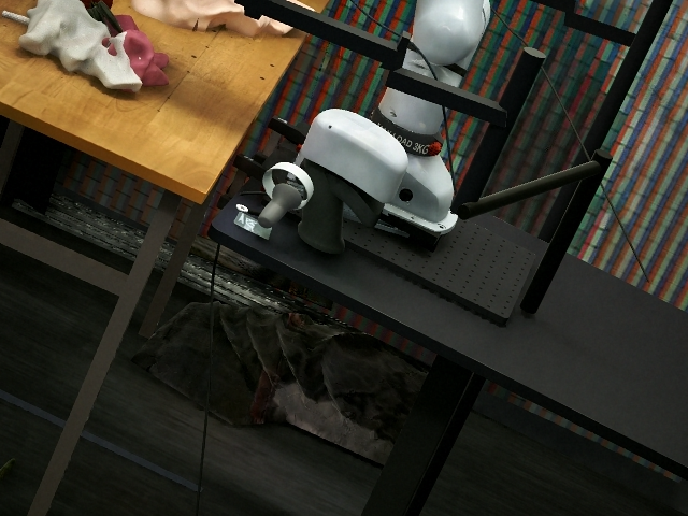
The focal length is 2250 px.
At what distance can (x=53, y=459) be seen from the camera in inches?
152.76

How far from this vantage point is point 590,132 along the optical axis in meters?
4.208

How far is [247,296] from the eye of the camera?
17.059 ft

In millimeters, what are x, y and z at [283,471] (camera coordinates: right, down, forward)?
(-126, 444, 4673)

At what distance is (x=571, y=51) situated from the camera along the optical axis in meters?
4.852

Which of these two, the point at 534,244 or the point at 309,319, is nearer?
the point at 534,244

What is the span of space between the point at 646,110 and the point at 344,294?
142.0 cm

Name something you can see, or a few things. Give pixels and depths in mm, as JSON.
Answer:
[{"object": "headset", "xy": [376, 165], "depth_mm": 3650}, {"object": "white towel", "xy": [77, 39], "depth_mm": 3777}, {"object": "pink cloth", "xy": [137, 41], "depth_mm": 3762}, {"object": "controller", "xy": [276, 206], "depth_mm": 3634}]

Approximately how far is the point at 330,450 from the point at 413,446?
0.829m

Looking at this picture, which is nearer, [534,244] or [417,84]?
[417,84]

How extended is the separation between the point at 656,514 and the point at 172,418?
1190 mm

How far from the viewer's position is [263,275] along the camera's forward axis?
501.7 cm

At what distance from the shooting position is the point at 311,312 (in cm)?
525.2

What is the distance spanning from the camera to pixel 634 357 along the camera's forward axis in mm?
3891

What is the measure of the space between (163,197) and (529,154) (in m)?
1.470

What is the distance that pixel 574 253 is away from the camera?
16.429ft

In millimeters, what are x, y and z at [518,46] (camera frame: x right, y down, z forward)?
(380, -459, 4878)

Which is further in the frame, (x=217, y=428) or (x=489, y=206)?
(x=217, y=428)
